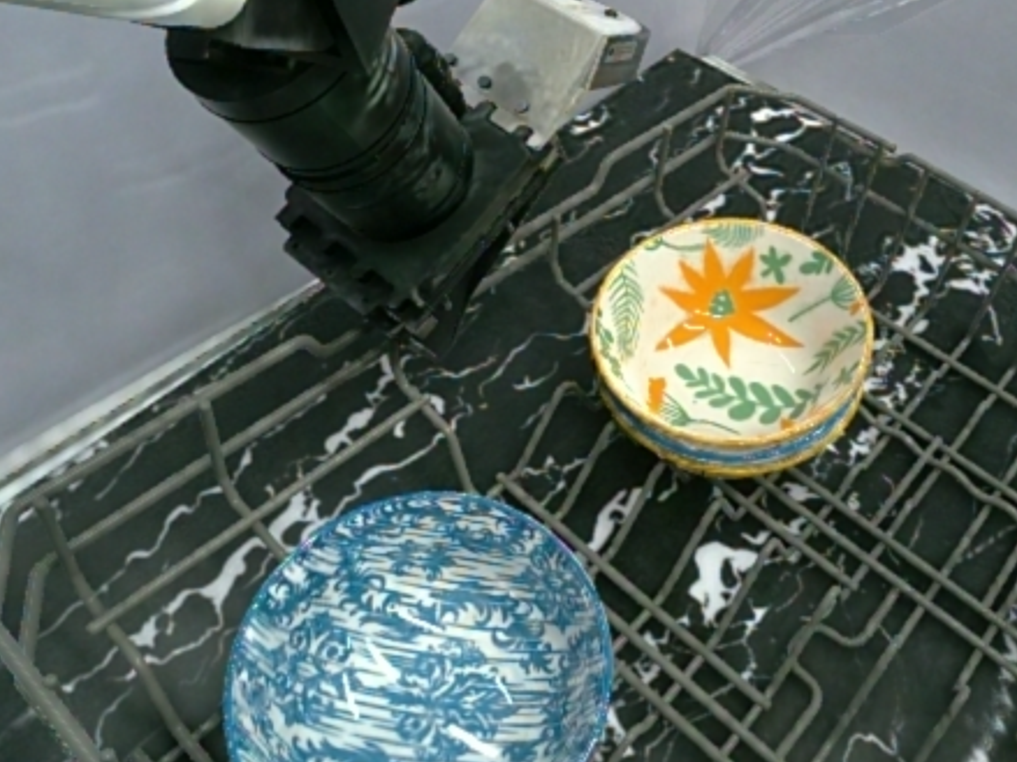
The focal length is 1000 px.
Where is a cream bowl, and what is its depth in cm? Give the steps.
Pixel: (774, 318)
Endpoints: (609, 272), (852, 394)
Span in pixels = √((852 - 609)² + (394 - 272)²) = 272 px
Actual span ≈ 12.2 cm
Depth = focal length × actual span / span in pixels = 1000 × 12.2 / 272 = 44.9 cm
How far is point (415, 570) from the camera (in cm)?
36.6
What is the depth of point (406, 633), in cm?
36.3
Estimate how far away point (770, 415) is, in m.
0.456
